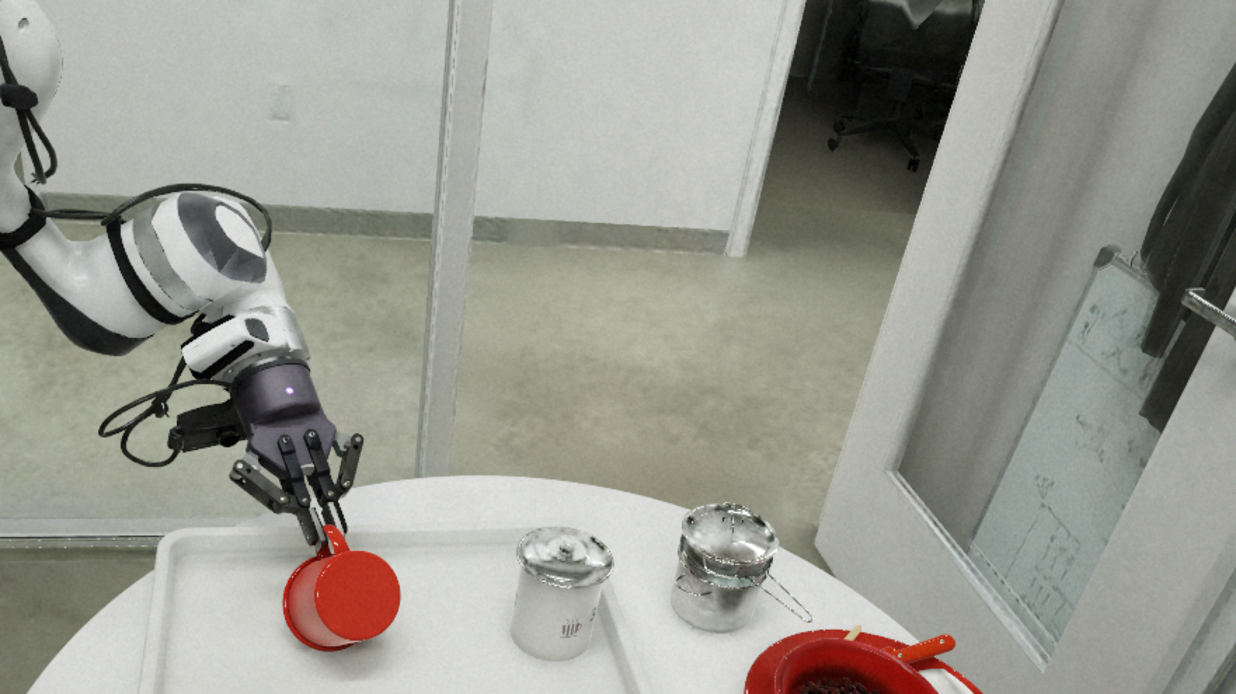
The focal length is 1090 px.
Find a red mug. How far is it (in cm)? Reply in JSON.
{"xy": [313, 609], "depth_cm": 94.5}
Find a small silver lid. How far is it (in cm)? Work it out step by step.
Location: (571, 558)
Endpoints: (517, 558), (612, 558)
Size in pixels = 612 - 517 = 95 px
True size ≈ 9.1 cm
Depth = focal length × true size / size in pixels = 1090 × 9.1 / 95 = 104.4 cm
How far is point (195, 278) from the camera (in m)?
0.941
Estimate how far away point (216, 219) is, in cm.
94.2
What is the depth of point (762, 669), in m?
1.054
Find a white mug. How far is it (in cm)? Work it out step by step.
Location: (549, 616)
Endpoints: (512, 609), (593, 625)
Size in pixels = √((593 - 512)² + (625 - 609)²) = 83 px
True size ≈ 7.9 cm
Depth = focal length × true size / size in pixels = 1090 × 7.9 / 83 = 103.7 cm
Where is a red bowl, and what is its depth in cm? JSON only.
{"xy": [859, 668], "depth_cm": 103.9}
